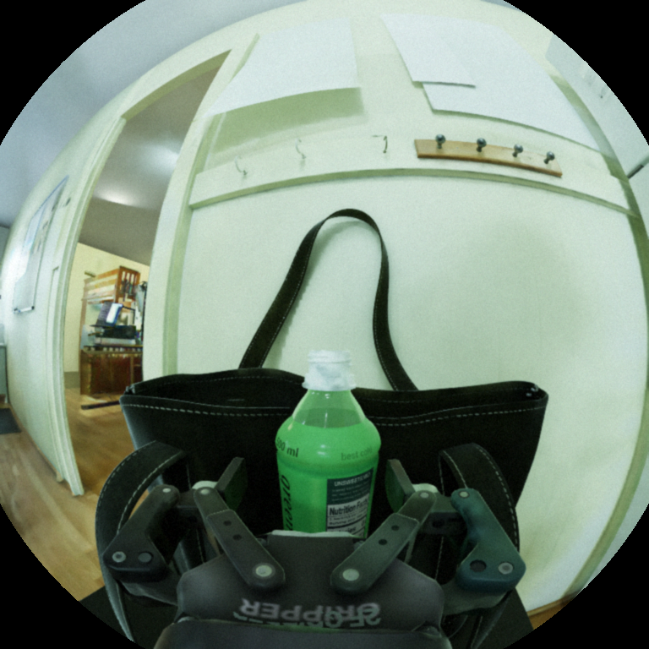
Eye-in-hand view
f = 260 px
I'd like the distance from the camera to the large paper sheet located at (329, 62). 41.7 cm.
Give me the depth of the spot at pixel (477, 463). 13.6 cm.
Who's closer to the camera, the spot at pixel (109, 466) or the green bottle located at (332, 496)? The green bottle located at (332, 496).
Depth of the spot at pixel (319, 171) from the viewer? 40.7 cm.
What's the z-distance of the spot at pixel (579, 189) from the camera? 28.0 cm.
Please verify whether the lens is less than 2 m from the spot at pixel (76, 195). Yes.
